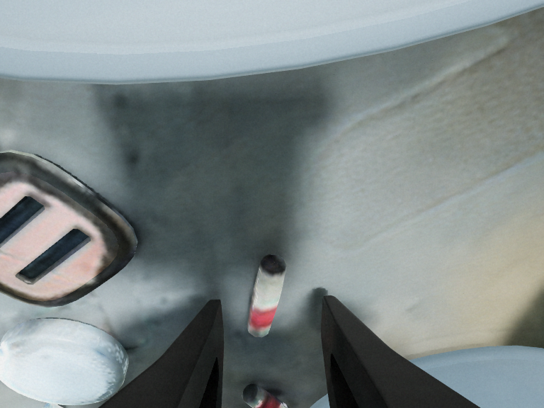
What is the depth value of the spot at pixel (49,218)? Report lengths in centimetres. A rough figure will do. About 10 centimetres
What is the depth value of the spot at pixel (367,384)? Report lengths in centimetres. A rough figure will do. About 7 centimetres
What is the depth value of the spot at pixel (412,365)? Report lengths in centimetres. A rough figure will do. About 7 centimetres
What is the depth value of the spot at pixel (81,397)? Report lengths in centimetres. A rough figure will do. About 14 centimetres
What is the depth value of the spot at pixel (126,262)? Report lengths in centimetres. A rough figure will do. About 11 centimetres
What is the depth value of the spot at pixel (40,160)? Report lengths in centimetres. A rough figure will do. About 9 centimetres
